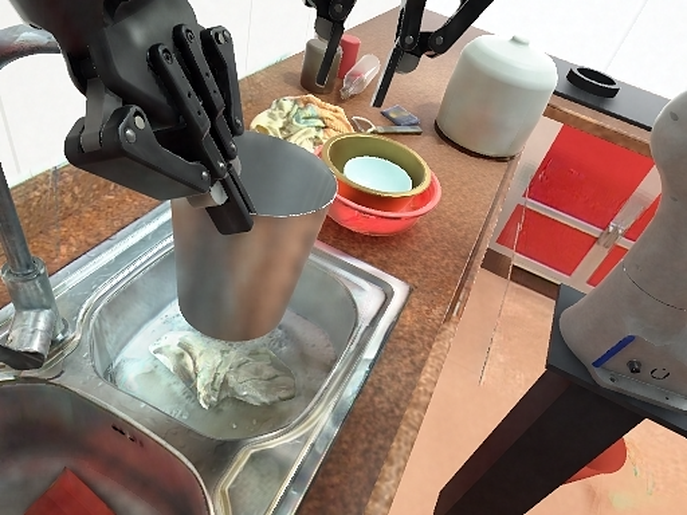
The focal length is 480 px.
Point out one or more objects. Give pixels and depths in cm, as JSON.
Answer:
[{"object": "blue packet", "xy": [407, 120], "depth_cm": 117.8}, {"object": "soaking cloth", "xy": [195, 353], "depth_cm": 72.5}, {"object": "translucent bottle", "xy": [362, 78], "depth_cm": 120.5}, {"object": "silver faucet", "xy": [28, 298], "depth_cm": 49.7}, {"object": "large domed container", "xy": [486, 111], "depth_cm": 105.4}]

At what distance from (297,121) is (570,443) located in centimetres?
78.5

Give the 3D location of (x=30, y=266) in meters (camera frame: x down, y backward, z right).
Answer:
(0.009, -0.486, -0.317)

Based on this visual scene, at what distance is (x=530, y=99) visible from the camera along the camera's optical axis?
1.031 metres

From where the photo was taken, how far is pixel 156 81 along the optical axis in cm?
20.5

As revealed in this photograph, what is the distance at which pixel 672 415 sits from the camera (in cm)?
66.6

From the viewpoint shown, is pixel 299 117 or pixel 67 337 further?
pixel 299 117

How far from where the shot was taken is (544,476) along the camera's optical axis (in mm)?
891

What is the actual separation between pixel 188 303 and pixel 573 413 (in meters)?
0.685

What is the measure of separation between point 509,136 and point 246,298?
3.048ft

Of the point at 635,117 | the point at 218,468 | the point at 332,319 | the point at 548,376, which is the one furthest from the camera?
the point at 635,117

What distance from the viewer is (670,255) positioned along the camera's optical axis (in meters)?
0.585

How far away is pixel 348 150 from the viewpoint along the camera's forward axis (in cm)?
89.8

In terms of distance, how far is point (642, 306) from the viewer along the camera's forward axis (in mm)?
629

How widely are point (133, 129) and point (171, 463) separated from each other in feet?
1.499

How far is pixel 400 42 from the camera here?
0.300 m

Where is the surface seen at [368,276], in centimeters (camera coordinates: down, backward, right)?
(3.1, -75.6, 3.9)

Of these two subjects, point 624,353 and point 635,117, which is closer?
point 624,353
